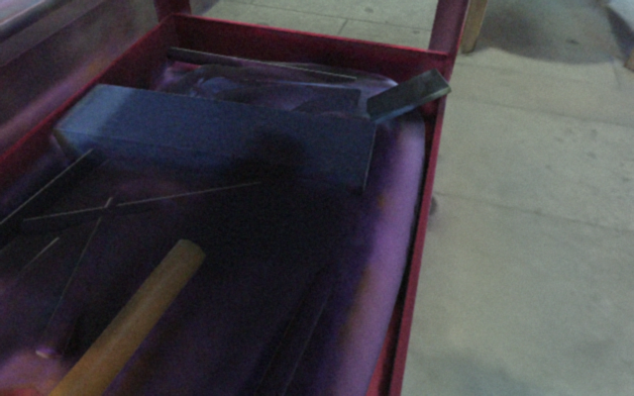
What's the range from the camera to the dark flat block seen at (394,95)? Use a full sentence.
Along the camera's viewing axis, the dark flat block seen at (394,95) is 43.7 cm out.
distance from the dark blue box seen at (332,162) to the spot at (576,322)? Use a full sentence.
The dark blue box seen at (332,162) and the spot at (576,322) are 27.0 cm apart.
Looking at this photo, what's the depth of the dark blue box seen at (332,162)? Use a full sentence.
The dark blue box seen at (332,162) has a depth from the camera of 35.8 cm.
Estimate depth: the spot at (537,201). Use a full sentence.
Measured from the camera, the spot at (537,201) is 50.2 cm away.
